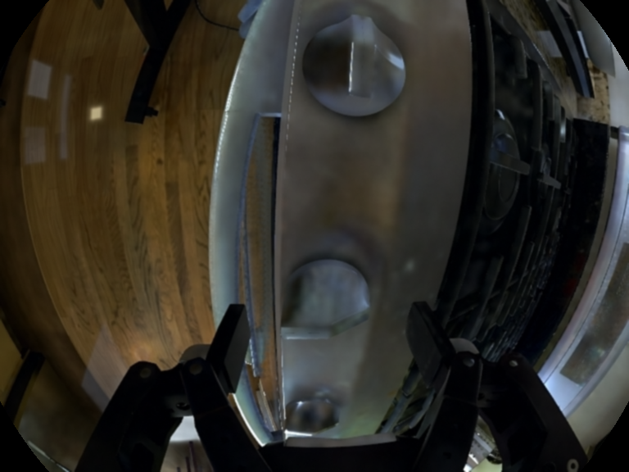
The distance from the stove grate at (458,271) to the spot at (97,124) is 1.152 meters.
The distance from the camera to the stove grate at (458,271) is 0.140 meters.
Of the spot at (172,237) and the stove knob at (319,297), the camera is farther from the spot at (172,237).
